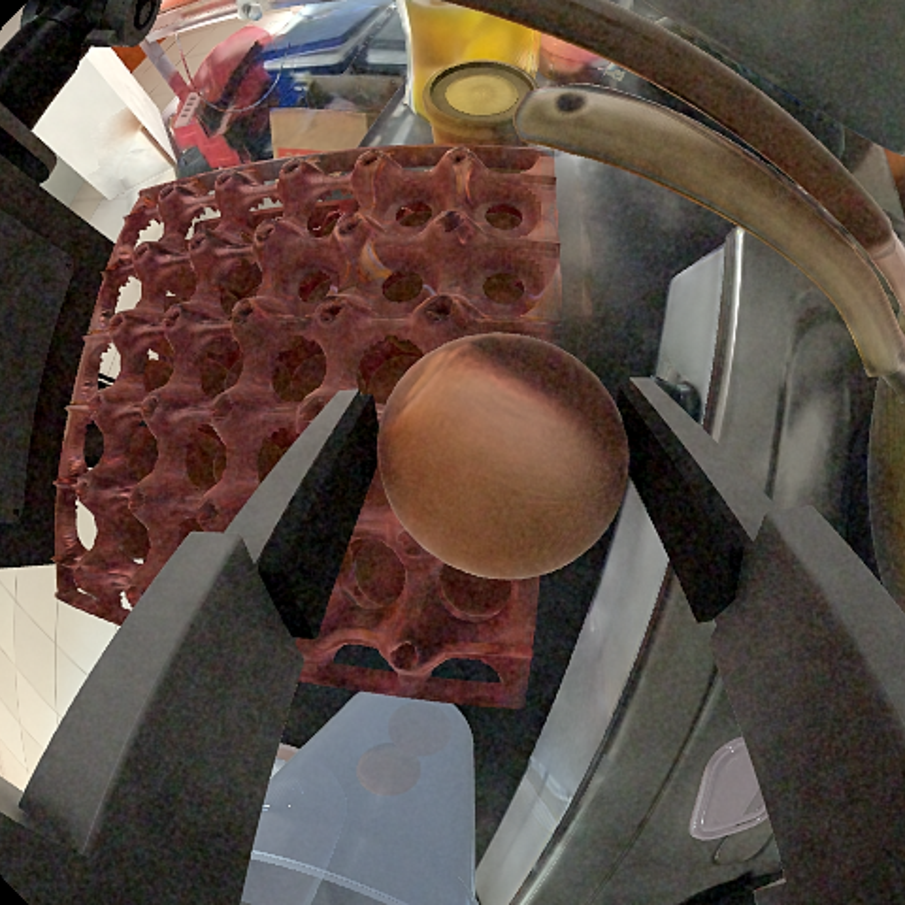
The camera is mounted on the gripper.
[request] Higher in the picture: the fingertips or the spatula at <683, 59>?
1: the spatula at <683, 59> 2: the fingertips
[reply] 1
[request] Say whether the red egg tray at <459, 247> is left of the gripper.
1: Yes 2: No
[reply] 1
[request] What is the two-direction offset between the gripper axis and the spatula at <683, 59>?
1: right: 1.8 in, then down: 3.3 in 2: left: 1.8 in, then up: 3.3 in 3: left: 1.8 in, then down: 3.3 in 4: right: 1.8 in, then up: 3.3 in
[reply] 4
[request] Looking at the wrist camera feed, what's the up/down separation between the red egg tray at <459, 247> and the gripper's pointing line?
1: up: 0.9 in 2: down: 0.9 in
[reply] 1
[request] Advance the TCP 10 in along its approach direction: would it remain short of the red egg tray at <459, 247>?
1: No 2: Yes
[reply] 1
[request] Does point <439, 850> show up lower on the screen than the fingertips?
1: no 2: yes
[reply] 2
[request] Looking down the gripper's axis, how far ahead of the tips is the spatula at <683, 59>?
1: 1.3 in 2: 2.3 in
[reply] 1
